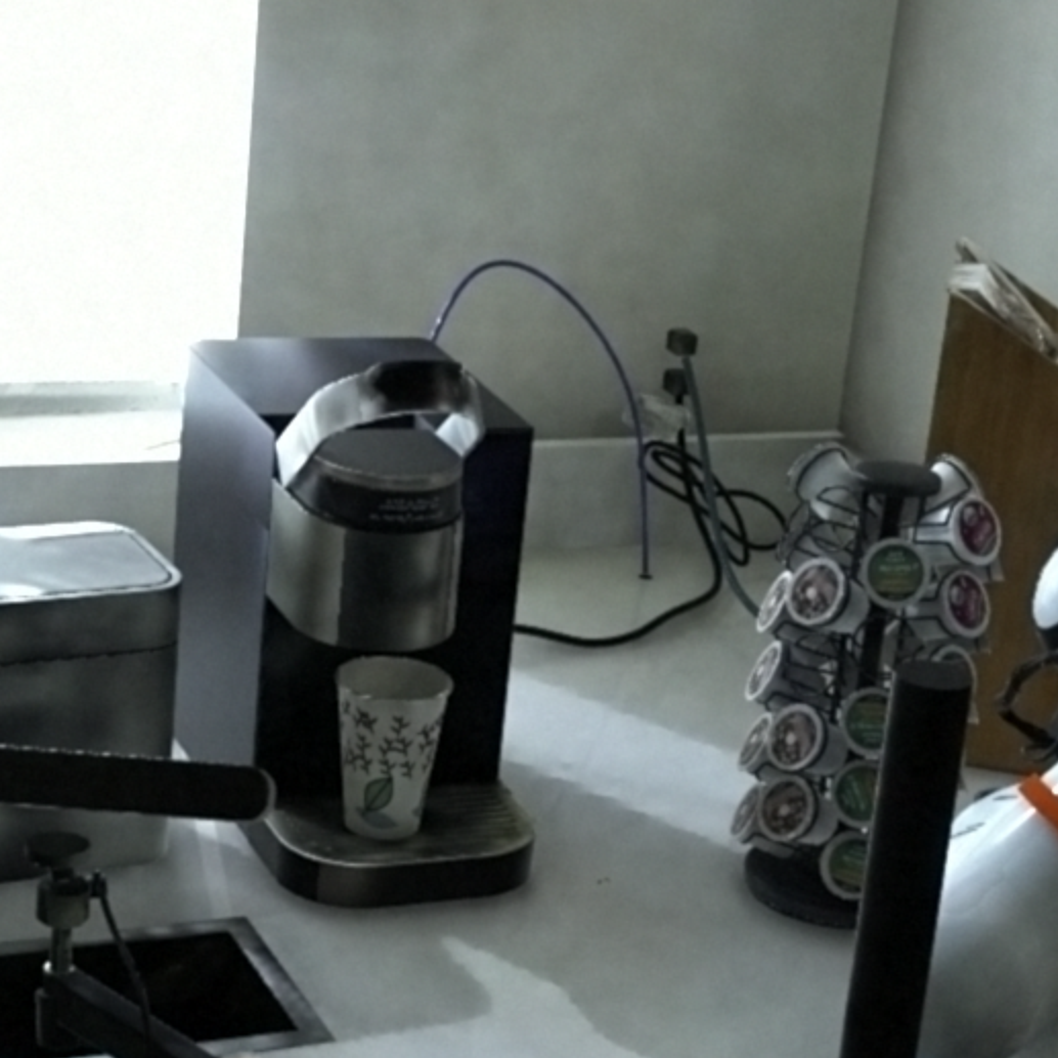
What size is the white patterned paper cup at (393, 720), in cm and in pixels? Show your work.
Actual size ~ 13.5 cm
Opposite edges: (393, 657), (393, 838)
Apparent size = 838 - 657 = 181 px
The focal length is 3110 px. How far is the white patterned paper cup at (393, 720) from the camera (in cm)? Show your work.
Distance = focal length * actual size / apparent size = 3110 * 13.5 / 181 = 232.0 cm
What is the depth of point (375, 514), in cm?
215.5
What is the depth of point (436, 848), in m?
2.296
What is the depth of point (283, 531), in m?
2.219
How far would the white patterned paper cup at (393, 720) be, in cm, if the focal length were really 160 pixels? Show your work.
Distance = focal length * actual size / apparent size = 160 * 13.5 / 181 = 11.9 cm
